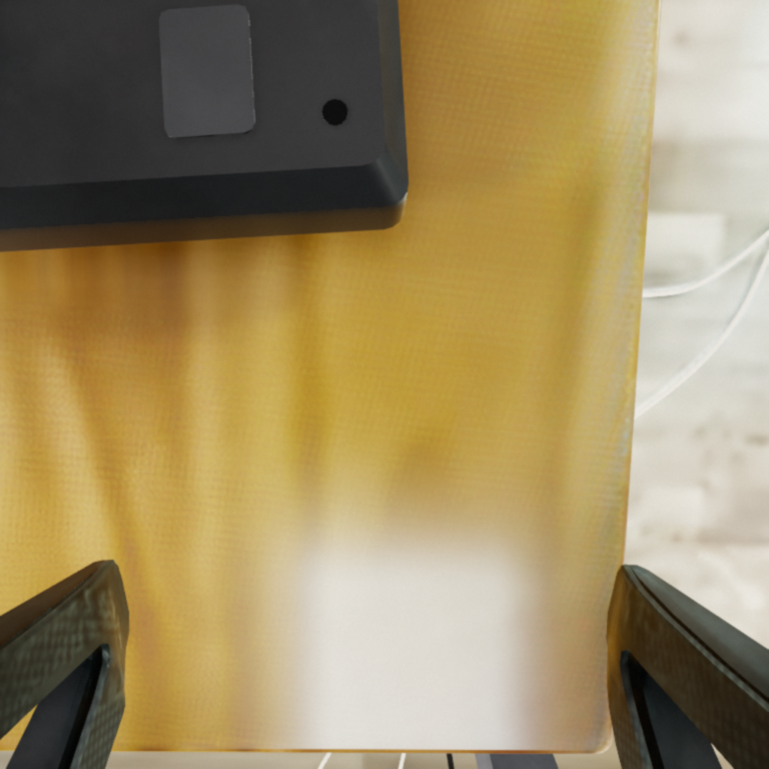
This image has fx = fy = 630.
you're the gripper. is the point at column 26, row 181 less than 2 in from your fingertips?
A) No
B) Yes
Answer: A
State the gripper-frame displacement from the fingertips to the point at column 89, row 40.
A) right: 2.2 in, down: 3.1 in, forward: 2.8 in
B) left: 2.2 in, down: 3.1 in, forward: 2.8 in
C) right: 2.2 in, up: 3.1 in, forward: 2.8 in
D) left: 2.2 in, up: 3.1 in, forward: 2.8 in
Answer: D
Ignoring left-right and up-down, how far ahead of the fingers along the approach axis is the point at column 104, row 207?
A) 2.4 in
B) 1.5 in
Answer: A
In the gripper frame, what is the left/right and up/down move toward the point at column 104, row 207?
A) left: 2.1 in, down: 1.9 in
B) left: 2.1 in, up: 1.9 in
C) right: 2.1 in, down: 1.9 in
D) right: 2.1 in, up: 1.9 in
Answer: B
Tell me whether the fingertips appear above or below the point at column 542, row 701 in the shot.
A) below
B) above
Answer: B
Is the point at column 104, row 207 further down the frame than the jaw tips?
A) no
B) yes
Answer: A
